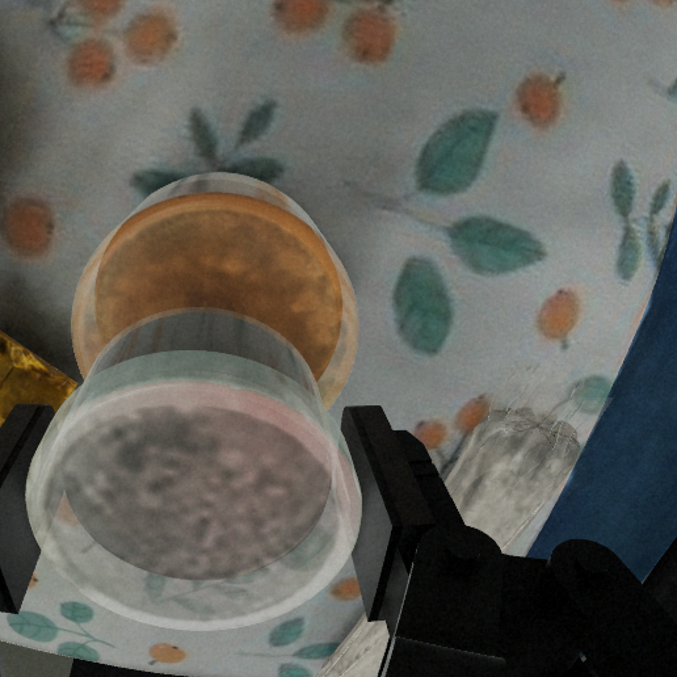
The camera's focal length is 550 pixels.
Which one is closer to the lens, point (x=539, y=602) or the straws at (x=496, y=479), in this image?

Point (x=539, y=602).

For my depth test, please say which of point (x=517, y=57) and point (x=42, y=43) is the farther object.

Point (x=517, y=57).

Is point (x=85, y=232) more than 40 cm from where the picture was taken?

No.

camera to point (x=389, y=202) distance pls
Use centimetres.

Approximately 21.2 cm.

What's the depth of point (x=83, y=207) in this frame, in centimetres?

Approximately 19.0 cm.

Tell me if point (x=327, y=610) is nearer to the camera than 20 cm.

No.

